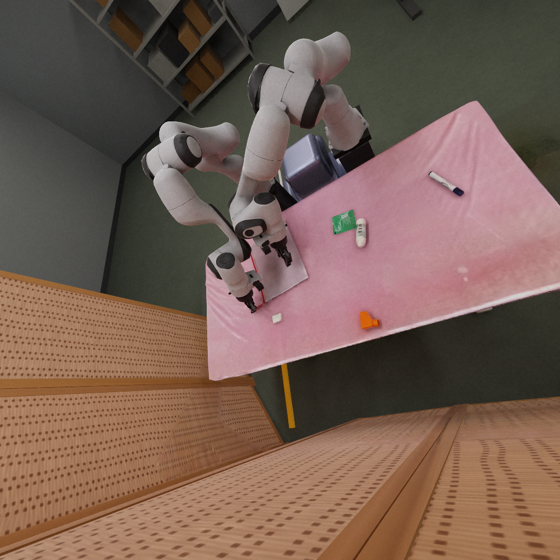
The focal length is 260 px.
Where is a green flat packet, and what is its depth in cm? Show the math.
Position in the image: (346, 217)
Opposite edges: (332, 225), (354, 218)
Size in the image = √((354 - 332)² + (225 - 218)²) = 23 px
Actual size ≈ 9.5 cm
Distance from the camera = focal length · actual size / size in the image = 260 · 9.5 / 23 = 107.4 cm
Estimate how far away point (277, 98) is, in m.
0.684
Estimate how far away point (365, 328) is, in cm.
89.8
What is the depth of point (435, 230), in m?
0.876
